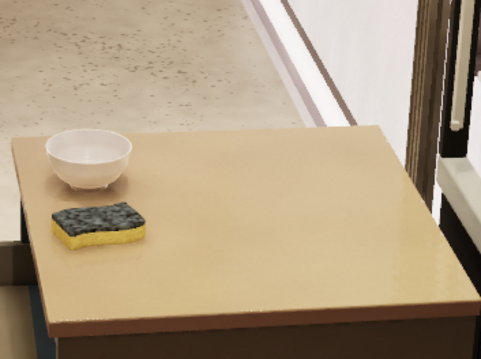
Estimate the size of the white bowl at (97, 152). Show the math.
Physical size ≈ 11.0 cm
Opposite edges: (49, 161), (128, 161)
Size in pixels = 128 - 49 = 79 px
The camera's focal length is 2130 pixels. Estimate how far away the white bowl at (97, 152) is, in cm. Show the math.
Depth = focal length * physical size / size in pixels = 2130 * 11.0 / 79 = 296.6 cm
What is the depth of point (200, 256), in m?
2.867
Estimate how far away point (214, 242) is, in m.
2.906
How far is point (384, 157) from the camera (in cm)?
319.4
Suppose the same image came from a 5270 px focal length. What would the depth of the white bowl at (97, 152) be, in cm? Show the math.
Depth = focal length * physical size / size in pixels = 5270 * 11.0 / 79 = 733.8 cm
